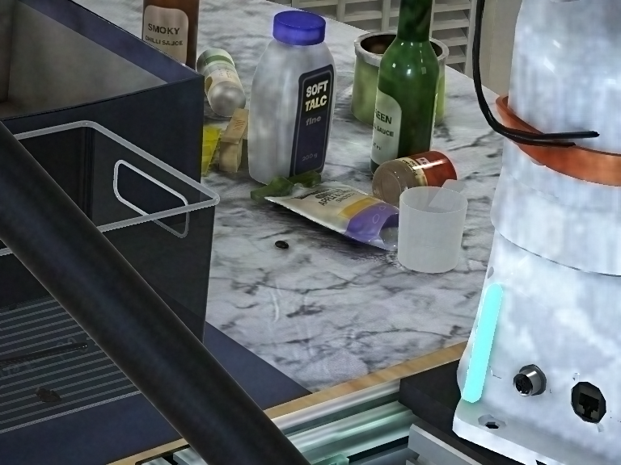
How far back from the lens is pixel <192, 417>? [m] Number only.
0.86
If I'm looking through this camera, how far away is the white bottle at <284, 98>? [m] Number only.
1.86
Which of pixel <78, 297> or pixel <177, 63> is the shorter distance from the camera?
pixel <78, 297>
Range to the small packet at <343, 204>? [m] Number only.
1.82
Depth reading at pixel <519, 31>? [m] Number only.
1.31
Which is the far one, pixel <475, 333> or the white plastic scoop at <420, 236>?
white plastic scoop at <420, 236>
